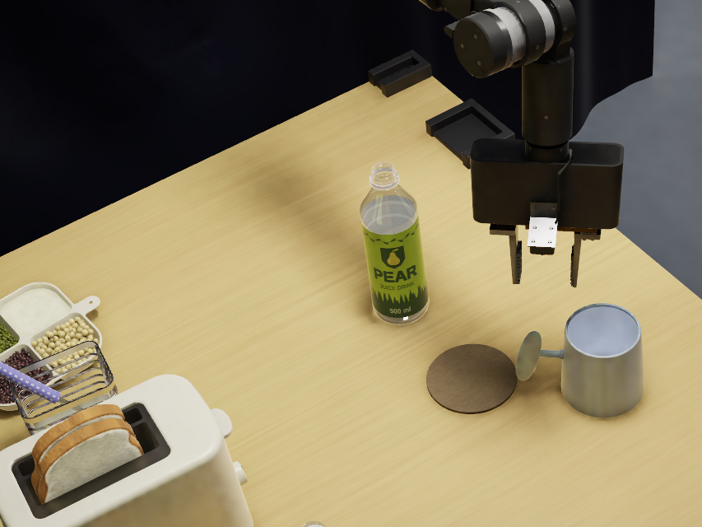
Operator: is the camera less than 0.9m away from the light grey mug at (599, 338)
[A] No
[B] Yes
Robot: [A] No
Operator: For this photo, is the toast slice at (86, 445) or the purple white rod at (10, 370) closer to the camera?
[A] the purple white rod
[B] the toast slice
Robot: [B] the toast slice
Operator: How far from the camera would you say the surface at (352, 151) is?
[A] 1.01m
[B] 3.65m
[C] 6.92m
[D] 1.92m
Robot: [D] 1.92m
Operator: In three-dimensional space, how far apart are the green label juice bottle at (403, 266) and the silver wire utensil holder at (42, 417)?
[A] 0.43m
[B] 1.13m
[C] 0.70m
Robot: [A] 0.43m
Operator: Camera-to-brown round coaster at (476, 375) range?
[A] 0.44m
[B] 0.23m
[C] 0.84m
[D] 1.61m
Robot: [D] 1.61m
